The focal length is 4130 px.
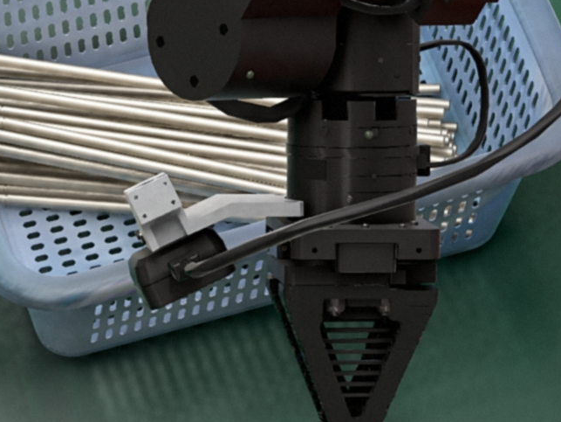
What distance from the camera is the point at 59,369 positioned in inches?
80.28

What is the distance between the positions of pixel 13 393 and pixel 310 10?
36.5 cm

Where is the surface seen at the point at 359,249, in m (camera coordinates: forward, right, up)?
(1.766, 0.034, -0.016)

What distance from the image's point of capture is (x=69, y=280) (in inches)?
76.69

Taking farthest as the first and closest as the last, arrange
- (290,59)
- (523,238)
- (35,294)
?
1. (523,238)
2. (35,294)
3. (290,59)

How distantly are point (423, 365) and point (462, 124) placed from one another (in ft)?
0.472

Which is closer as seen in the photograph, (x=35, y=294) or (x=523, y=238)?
(x=35, y=294)

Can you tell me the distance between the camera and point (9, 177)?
2090 millimetres

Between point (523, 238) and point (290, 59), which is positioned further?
point (523, 238)

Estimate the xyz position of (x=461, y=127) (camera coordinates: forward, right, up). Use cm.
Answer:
(211.3, 9.2, 4.2)

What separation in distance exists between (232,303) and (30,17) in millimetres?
192

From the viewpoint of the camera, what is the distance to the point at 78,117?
2.083 metres

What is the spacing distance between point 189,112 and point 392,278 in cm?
32.9

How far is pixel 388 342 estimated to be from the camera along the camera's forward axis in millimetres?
1798

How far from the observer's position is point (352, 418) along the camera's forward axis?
1801 millimetres

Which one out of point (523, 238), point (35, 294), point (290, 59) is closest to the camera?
point (290, 59)

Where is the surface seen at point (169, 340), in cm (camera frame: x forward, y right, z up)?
(204.8, -5.5, -6.4)

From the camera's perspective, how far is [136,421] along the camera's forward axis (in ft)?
6.626

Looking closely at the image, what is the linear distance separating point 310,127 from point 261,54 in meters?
0.070

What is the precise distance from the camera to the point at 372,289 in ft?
5.838

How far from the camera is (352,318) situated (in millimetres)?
1790

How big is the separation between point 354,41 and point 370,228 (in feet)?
0.267
